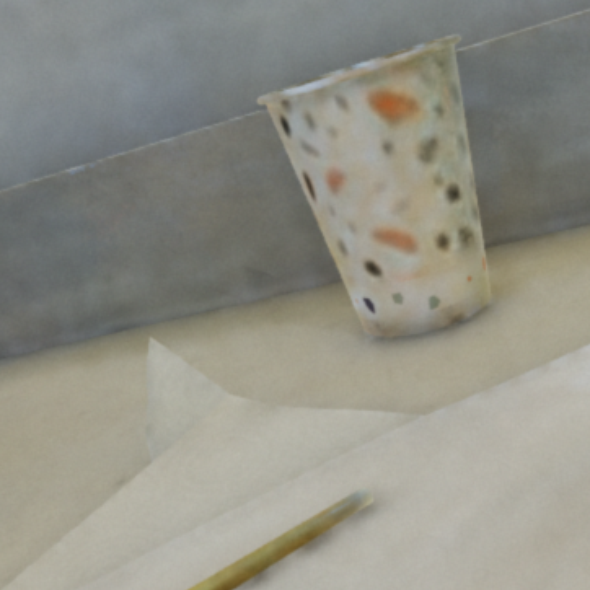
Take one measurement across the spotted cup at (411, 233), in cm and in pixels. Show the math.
True span ≈ 11.4 cm
Opposite edges: (357, 63), (441, 327)
Span in the image = √((441 - 357)² + (327 - 63)²) = 277 px
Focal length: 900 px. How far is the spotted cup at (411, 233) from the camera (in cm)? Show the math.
Depth = focal length × true span / span in the image = 900 × 11.4 / 277 = 37.0 cm
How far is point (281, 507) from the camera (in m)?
0.247
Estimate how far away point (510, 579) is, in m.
0.159
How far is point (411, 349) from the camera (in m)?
0.361
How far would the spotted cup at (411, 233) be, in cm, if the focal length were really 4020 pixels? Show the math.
Depth = focal length × true span / span in the image = 4020 × 11.4 / 277 = 165.4 cm
